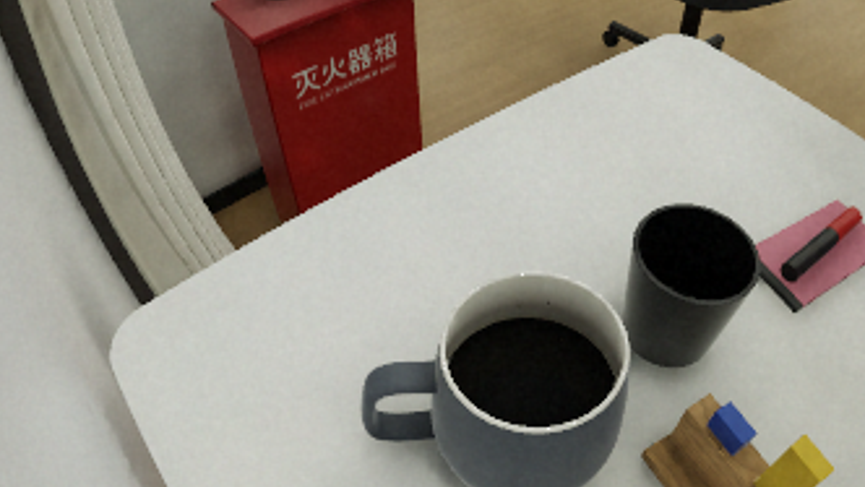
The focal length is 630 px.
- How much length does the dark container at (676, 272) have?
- 9.1 cm.
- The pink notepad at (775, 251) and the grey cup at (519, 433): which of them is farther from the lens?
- The pink notepad.
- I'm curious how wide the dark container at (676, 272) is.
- 6.4 cm.
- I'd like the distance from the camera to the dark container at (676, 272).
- 37.2 cm.
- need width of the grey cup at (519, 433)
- 8.8 cm.
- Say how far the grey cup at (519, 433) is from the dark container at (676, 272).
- 18.1 cm.
